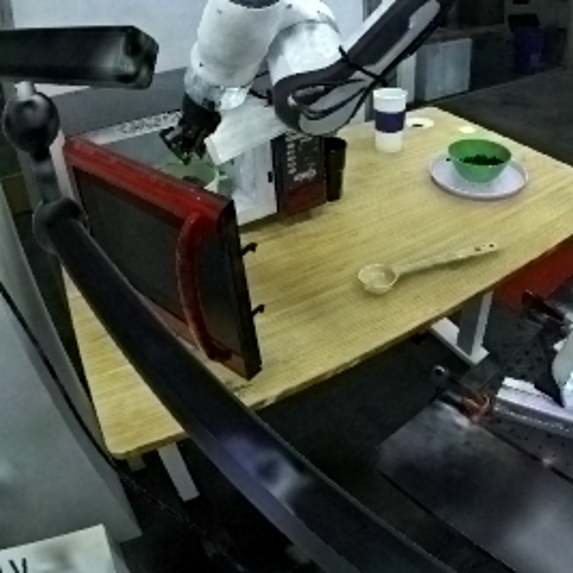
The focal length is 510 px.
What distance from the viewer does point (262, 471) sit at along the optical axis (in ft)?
0.54

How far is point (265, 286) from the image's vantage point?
91.6cm

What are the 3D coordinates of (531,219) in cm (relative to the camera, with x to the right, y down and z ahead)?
(52.4, -12.3, 101.0)

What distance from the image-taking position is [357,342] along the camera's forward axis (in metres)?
0.80

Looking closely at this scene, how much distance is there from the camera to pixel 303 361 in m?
0.77

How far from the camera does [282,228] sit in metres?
1.06

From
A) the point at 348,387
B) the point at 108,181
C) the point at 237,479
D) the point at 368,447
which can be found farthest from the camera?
the point at 348,387

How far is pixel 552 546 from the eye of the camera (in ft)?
1.81

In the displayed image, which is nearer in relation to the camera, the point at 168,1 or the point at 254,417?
the point at 254,417

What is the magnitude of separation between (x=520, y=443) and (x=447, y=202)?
0.60 metres

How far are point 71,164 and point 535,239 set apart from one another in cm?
87.4

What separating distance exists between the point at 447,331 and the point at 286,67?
1.53m

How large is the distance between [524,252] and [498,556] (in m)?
0.59

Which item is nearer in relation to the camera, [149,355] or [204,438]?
[204,438]

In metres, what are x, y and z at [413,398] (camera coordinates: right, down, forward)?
(0.413, 0.392, 1.691)

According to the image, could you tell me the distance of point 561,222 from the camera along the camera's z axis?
992mm

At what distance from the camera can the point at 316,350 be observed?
0.79 metres
